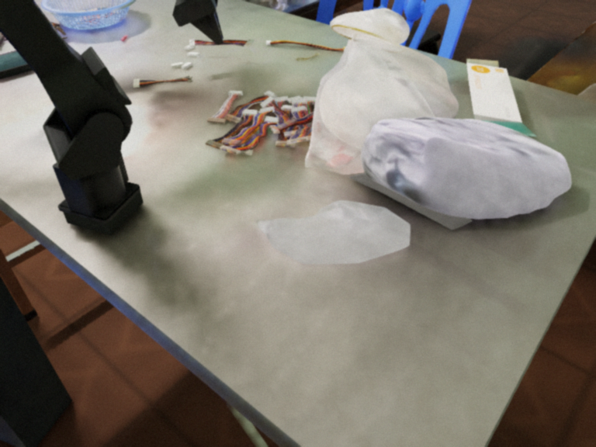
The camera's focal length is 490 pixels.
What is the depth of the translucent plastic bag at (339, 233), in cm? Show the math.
True size ≈ 14.4 cm
Endpoints: (277, 249), (402, 218)
Apparent size = sqrt((402 - 277)^2 + (249 - 218)^2) = 129 px
Depth = focal length * true size / apparent size = 490 * 14.4 / 129 = 54.7 cm
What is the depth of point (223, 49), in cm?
92.9
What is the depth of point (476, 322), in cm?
45.0
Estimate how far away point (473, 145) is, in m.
0.58
